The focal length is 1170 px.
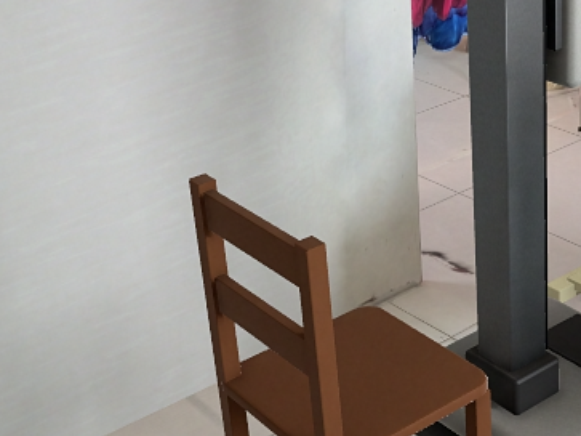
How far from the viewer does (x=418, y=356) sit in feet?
6.918

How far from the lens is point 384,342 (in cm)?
216.2

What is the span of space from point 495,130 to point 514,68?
0.129m

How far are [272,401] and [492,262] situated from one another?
529 millimetres

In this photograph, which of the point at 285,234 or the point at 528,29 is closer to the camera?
the point at 285,234

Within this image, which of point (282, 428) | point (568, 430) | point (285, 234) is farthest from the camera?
point (568, 430)

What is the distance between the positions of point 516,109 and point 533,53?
4.18 inches

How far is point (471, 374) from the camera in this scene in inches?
80.41

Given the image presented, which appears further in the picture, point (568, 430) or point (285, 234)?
point (568, 430)

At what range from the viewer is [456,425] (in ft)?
7.899

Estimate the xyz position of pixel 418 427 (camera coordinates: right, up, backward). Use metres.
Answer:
(0.213, -0.346, -1.950)

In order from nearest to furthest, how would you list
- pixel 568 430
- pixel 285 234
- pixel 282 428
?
pixel 285 234 → pixel 282 428 → pixel 568 430

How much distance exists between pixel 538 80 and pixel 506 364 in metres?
0.594

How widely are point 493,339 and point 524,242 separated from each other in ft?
0.764

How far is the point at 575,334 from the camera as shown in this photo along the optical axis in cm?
256.6

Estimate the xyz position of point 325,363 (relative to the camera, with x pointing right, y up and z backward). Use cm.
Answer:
(5.4, -21.9, -178.9)

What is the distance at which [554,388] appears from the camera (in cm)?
238.2

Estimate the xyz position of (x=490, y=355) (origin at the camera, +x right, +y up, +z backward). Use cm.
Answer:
(40.7, -27.9, -237.1)

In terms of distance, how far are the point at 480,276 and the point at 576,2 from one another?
0.584 m

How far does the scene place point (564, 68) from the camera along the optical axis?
82.94 inches

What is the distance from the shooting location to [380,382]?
205.1cm

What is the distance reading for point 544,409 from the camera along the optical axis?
235.2 cm
